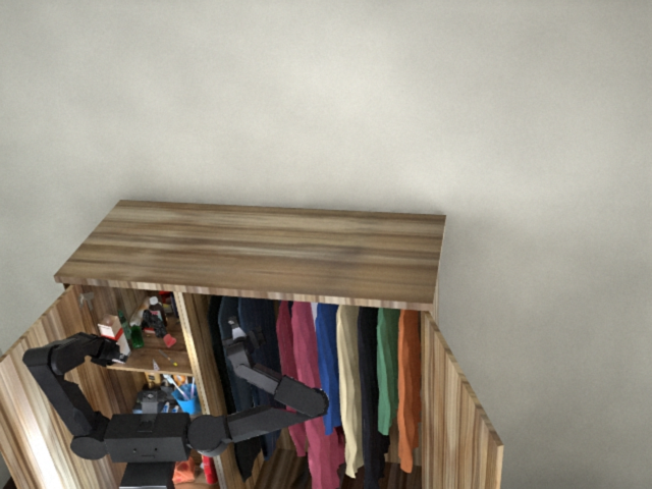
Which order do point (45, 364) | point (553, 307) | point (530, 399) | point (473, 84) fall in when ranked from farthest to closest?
point (530, 399)
point (553, 307)
point (473, 84)
point (45, 364)

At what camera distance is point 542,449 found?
3338 mm

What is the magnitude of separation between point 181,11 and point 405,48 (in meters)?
0.793

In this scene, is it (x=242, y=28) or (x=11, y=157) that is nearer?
(x=242, y=28)

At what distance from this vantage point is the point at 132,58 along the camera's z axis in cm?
266.9

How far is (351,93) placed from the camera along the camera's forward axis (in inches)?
100.75

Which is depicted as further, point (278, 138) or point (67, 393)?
point (278, 138)

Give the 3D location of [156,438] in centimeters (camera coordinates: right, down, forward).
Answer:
(-54.7, 62.5, 233.1)

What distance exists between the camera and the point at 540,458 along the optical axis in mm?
3374

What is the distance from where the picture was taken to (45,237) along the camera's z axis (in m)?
3.267

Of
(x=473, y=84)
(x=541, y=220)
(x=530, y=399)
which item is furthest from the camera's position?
(x=530, y=399)

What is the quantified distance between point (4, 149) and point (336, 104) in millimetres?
1458

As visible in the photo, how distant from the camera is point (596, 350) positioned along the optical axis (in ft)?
9.703

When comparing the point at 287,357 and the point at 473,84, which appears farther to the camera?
the point at 287,357

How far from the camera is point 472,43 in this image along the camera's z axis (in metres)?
2.371

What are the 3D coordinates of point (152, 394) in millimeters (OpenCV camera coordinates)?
(-585, 506, 2436)

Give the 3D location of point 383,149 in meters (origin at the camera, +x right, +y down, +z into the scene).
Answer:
(0.211, -0.350, 2.655)

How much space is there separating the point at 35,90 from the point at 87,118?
8.87 inches

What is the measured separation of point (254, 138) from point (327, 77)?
15.26 inches

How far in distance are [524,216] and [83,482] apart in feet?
6.436

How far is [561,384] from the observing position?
309.6cm

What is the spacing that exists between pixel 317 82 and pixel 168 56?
0.557 m

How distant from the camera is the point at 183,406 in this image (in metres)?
3.088
